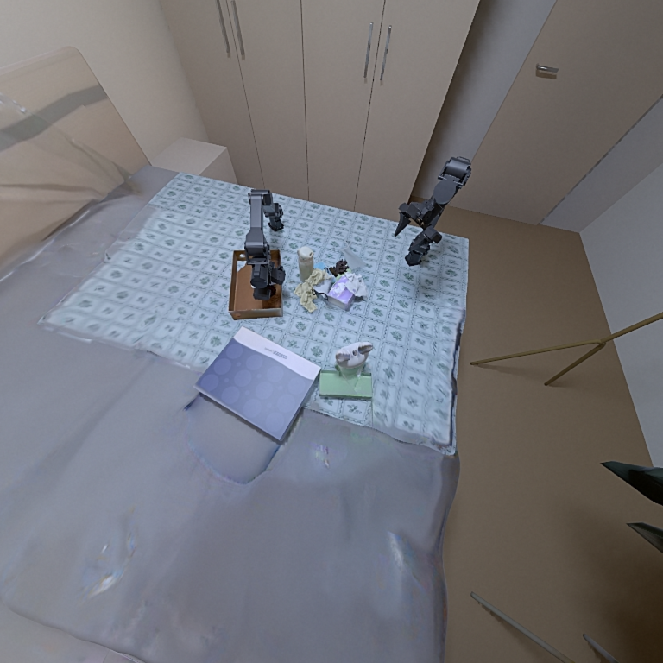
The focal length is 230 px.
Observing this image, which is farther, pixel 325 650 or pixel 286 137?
pixel 286 137

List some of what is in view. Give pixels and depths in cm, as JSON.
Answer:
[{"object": "small green carton", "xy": [331, 387], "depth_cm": 83.3}, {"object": "yellow towel", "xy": [316, 274], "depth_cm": 100.3}, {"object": "purple tissue pack", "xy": [343, 299], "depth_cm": 98.7}, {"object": "white plush rabbit", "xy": [349, 363], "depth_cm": 78.4}]

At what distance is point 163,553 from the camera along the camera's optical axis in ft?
2.123

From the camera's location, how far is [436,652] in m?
0.571

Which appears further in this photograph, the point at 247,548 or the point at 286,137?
the point at 286,137

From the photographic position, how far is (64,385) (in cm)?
82.8

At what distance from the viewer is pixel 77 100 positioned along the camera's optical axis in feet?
3.663

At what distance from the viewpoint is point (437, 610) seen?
60.4cm

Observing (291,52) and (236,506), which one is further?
(291,52)

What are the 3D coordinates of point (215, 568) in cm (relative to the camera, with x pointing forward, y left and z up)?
(61.9, 31.1, -63.4)

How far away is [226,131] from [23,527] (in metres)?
2.528

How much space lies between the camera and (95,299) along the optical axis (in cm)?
98.9

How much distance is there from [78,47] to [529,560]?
3427mm

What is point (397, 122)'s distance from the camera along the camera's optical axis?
154.8 cm

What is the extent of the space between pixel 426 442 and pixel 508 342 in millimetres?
1362

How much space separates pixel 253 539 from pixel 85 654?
1.451 ft

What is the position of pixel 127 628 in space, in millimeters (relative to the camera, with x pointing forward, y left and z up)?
(558, 493, -715)

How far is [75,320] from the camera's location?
0.944 m
